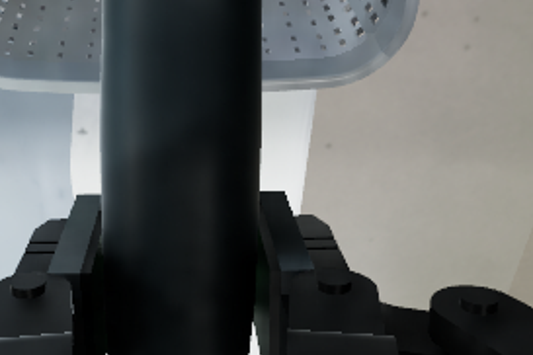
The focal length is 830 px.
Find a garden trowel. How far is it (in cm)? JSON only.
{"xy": [164, 322], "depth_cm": 12.9}
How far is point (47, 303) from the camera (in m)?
0.112
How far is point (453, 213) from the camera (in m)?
1.226
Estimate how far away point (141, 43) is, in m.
0.120
